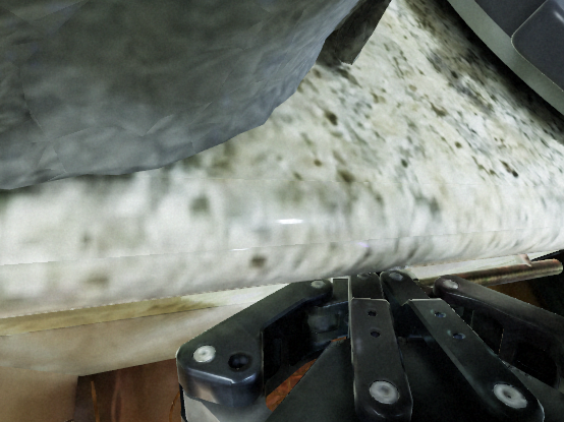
<question>Hey, which is nearer the camera, the spot at pixel (102,163) or the spot at pixel (341,301)?</question>
<answer>spot at pixel (102,163)</answer>
<question>So is the spot at pixel (60,342) further from the camera than 50 cm, would you say?</question>
<answer>No</answer>
<question>i need the depth for the spot at pixel (359,63)
Report lengths in centimetres. Round it.</question>
<answer>13</answer>
<question>Compute the depth of the spot at pixel (128,173) in camera coordinates. Report lengths in centimetres. Round it.</question>
<answer>7</answer>
<question>What's the camera depth reading for the spot at pixel (332,242), in centimetres? Round it.</question>
<answer>9</answer>
<question>Find the distance between the spot at pixel (359,63) and the spot at pixel (229,409). Report lengths in centimetres. Round it.</question>
<answer>13</answer>
<question>i need the depth for the spot at pixel (229,409)
Report lengths in centimetres. Round it.</question>
<answer>8</answer>
